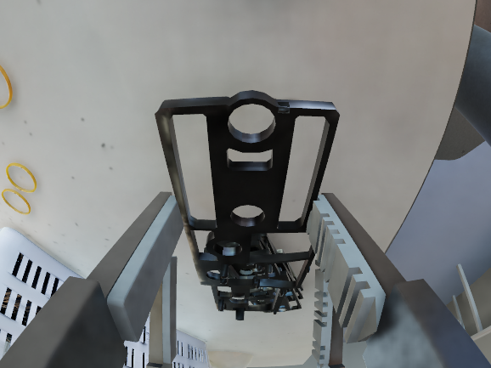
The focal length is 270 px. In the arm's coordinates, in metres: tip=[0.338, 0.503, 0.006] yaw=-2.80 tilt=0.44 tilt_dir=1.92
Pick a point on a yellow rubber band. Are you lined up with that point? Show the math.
Yellow rubber band: at (11, 94)
Where the gripper would land: (246, 112)
Gap right in the picture ≈ -0.125 m
Gap up in the picture ≈ 0.022 m
Picture right, in the arm's axes = (cos(yaw), sin(yaw)) = (cos(-2.80), sin(-2.80)) = (-0.942, -0.335)
Picture up, in the arm's axes = (-sin(yaw), cos(yaw)) = (0.335, -0.942)
Move = gap right × picture right + gap up × picture up = -0.125 × (-0.942, -0.335) + 0.022 × (0.335, -0.942) = (0.125, 0.021) m
Target = tip + move = (0.338, 0.503) + (0.125, 0.021) = (0.463, 0.524) m
Length of the move = √(0.125² + 0.021²) = 0.127 m
Lined up (within 0.02 m)? 0.127 ≥ 0.02, so no
